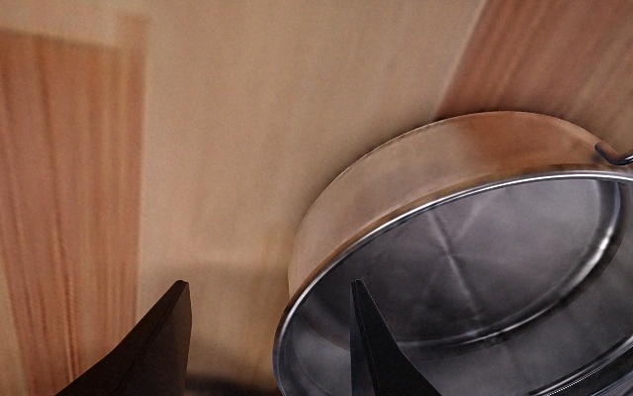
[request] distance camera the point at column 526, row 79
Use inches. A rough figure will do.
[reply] 4 in
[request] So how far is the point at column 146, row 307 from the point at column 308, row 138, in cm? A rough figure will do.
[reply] 7 cm
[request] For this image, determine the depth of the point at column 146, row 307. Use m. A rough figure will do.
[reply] 0.14 m
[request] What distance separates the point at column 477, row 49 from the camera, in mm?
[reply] 98 mm
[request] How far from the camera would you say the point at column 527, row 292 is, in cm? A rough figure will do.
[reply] 15 cm
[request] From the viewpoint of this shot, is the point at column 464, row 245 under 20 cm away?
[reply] yes
